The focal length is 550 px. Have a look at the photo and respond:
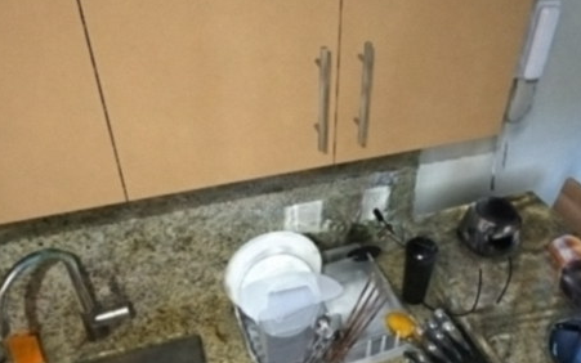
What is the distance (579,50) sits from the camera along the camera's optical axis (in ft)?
5.07

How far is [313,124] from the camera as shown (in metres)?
1.03

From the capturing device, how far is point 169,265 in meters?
1.51

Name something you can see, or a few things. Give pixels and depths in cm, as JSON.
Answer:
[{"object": "tap spout", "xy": [95, 335], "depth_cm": 146.8}, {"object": "orange sponge", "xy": [34, 362], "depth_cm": 139.5}]

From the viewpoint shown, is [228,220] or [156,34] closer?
[156,34]

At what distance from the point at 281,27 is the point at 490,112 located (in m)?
0.51

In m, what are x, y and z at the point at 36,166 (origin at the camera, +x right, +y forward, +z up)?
(-0.403, 0.916, 0.022)

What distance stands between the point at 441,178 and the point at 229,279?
72.1cm

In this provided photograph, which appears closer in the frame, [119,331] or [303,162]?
[303,162]

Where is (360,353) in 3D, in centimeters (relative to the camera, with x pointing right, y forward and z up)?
(17.6, 135.6, -43.5)

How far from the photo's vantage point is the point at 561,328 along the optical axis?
1.24 meters

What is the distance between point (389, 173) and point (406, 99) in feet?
1.73

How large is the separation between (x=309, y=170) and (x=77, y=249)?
2.005 ft

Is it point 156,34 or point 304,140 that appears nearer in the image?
point 156,34

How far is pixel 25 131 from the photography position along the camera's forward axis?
0.88 meters

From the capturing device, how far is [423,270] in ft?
4.79

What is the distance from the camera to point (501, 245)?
60.25 inches

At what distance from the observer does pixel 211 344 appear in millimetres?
1460
